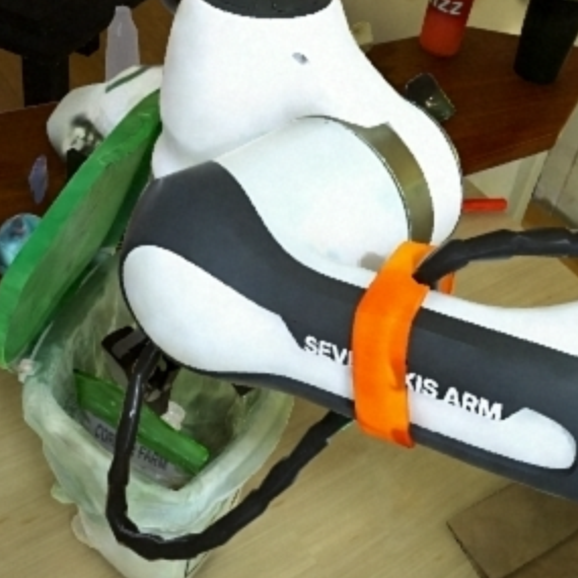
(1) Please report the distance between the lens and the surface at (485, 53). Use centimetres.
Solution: 144
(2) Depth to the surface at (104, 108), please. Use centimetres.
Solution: 107
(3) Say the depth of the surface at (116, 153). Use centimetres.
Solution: 67
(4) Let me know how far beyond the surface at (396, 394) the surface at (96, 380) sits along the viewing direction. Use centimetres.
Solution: 46
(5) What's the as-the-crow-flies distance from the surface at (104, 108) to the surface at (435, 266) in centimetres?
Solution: 80
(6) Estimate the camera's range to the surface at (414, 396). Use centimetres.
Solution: 34
